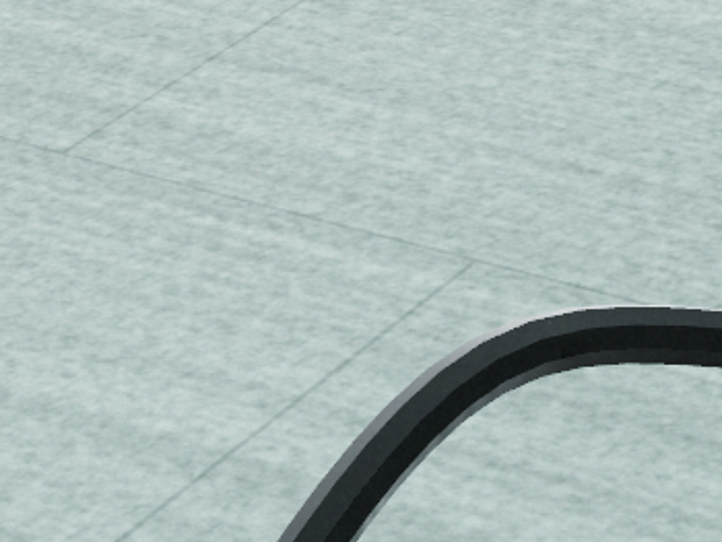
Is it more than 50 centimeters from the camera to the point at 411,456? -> Nope
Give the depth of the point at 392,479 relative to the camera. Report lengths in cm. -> That's 29.0 centimeters.
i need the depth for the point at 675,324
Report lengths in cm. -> About 30.5 centimeters from the camera.
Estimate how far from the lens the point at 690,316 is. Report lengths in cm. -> Roughly 30.7 centimeters.
